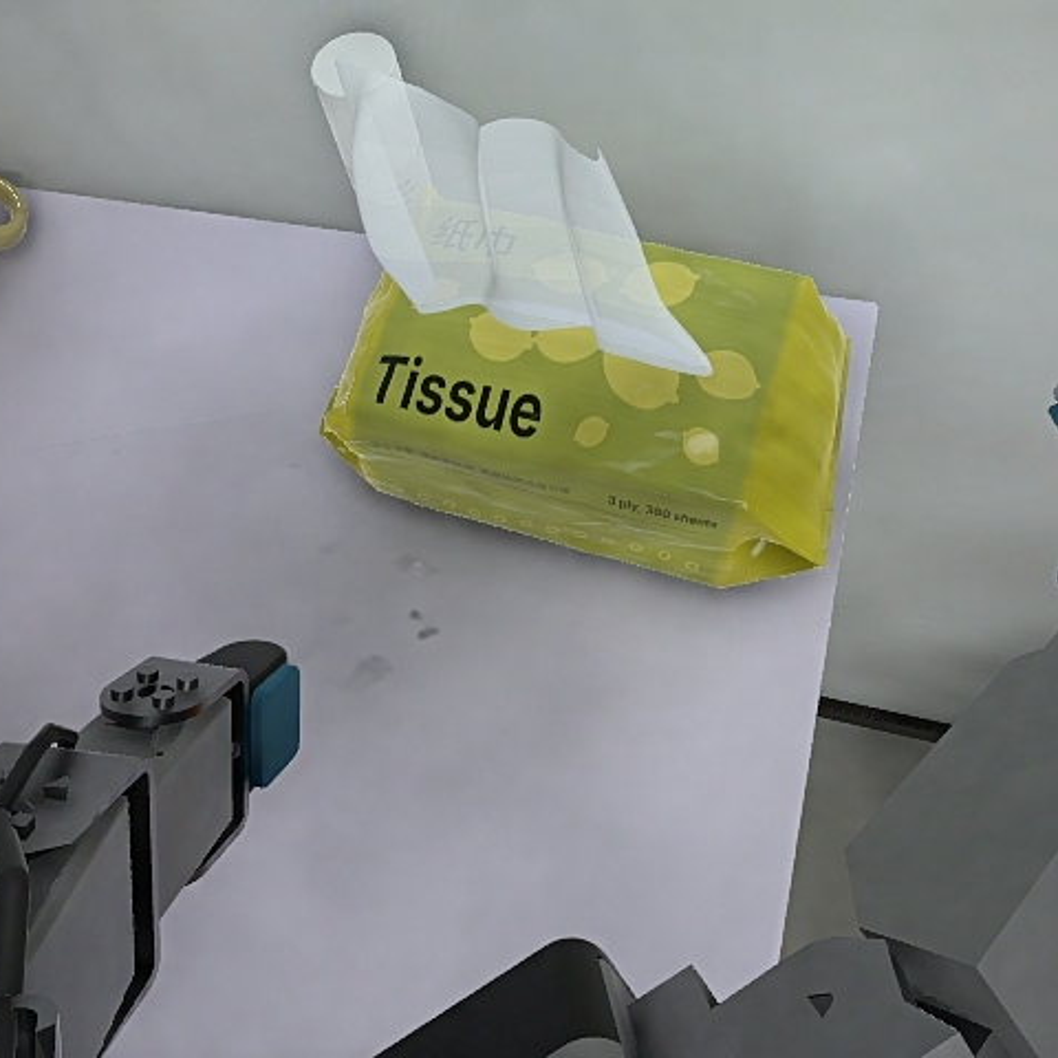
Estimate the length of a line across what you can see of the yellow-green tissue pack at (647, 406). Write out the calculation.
Actual size ≈ 18.1 cm
Opposite edges: (354, 345), (839, 447)
Apparent size = sqrt((839 - 354)^2 + (447 - 345)^2) = 496 px
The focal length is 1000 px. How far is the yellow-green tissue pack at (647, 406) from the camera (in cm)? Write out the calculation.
Depth = focal length * actual size / apparent size = 1000 * 18.1 / 496 = 36.5 cm
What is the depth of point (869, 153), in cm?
36.9
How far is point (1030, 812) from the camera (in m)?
0.094
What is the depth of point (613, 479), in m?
0.347
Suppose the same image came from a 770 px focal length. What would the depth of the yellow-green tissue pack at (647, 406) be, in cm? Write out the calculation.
Depth = focal length * actual size / apparent size = 770 * 18.1 / 496 = 28.1 cm
